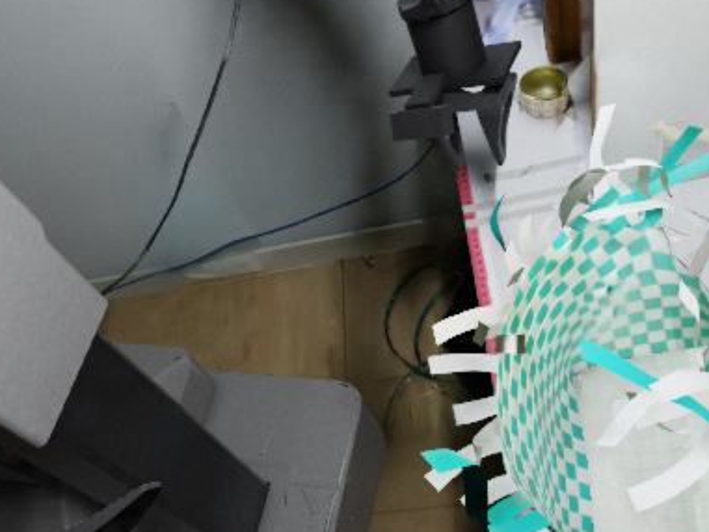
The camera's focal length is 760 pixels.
depth at the cup at 544,79: 33.7 inches.
depth reading for the surface at 535,328: 22.0 inches.
camera range to the surface at 670,525: 22.7 inches.
